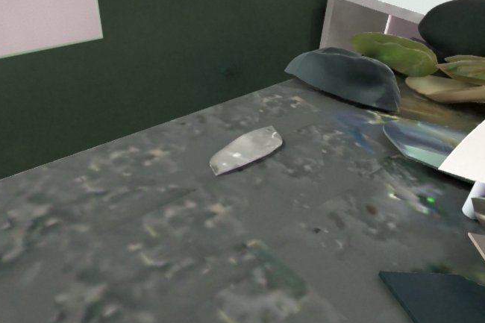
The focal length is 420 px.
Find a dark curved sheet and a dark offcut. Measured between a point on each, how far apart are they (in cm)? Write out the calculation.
Dark curved sheet: at (371, 79), depth ≈ 47.7 cm
Dark offcut: at (457, 306), depth ≈ 26.5 cm
Difference in the image plane ≈ 18.4 cm
Depth difference = 47.7 − 26.5 = 21.2 cm
Distance = √(difference in the image plane² + depth difference²) = √(18.4² + 21.2²) = 28.1 cm
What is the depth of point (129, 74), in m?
0.657
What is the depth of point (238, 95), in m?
0.844
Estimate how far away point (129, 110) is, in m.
0.689
